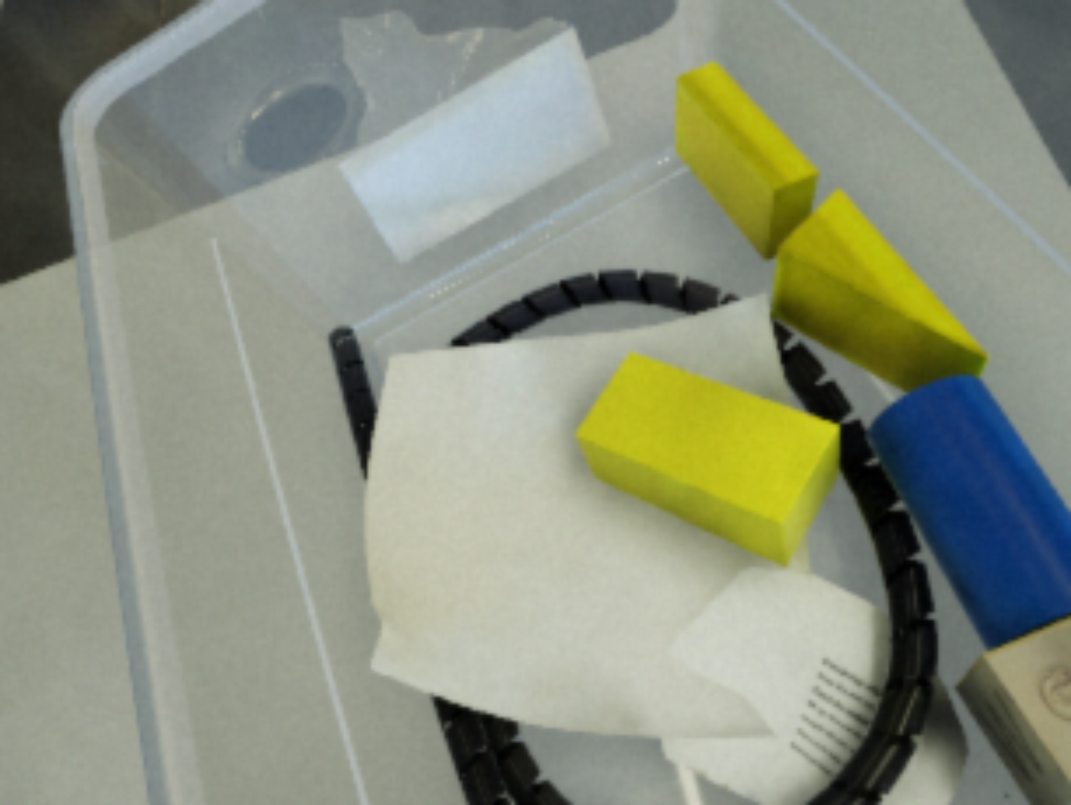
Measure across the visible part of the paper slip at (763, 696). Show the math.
True size ≈ 5.7 cm
Opposite edges: (720, 783), (822, 579)
Apparent size = √((822 - 720)² + (783 - 579)²) = 228 px
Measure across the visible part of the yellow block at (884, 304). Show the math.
True size ≈ 3.1 cm
Opposite edges: (833, 351), (916, 276)
Apparent size = √((916 - 833)² + (351 - 276)²) = 112 px
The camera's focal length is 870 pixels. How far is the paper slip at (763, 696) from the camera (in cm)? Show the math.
Distance from the camera = focal length · true size / apparent size = 870 · 5.7 / 228 = 21.8 cm
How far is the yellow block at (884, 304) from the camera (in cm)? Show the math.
Distance from the camera = focal length · true size / apparent size = 870 · 3.1 / 112 = 24.1 cm
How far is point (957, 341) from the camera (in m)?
0.208
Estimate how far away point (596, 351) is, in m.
0.269
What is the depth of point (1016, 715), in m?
0.173
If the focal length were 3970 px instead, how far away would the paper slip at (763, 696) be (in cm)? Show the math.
Distance from the camera = focal length · true size / apparent size = 3970 · 5.7 / 228 = 99.2 cm
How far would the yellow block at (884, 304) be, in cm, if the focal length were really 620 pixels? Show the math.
Distance from the camera = focal length · true size / apparent size = 620 · 3.1 / 112 = 17.2 cm
